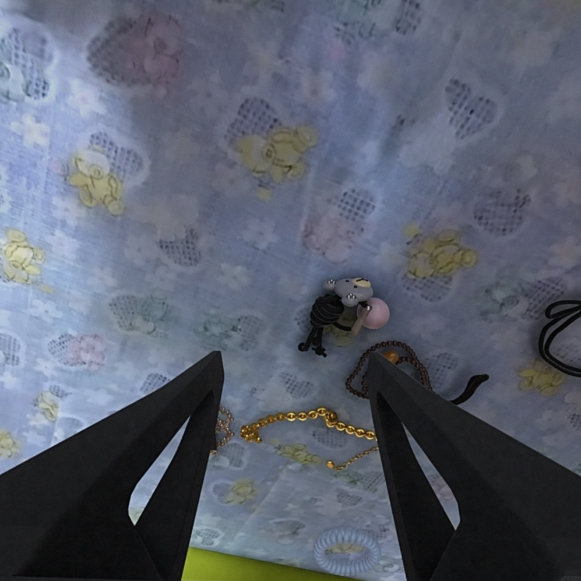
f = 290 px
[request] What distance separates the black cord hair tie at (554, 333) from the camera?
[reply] approximately 5.7 in
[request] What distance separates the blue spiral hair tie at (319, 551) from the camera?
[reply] approximately 8.9 in
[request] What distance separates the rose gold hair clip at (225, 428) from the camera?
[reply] approximately 7.6 in
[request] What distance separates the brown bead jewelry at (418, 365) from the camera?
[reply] approximately 6.3 in
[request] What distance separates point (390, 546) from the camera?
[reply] approximately 9.2 in
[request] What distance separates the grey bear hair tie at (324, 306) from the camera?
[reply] approximately 5.5 in
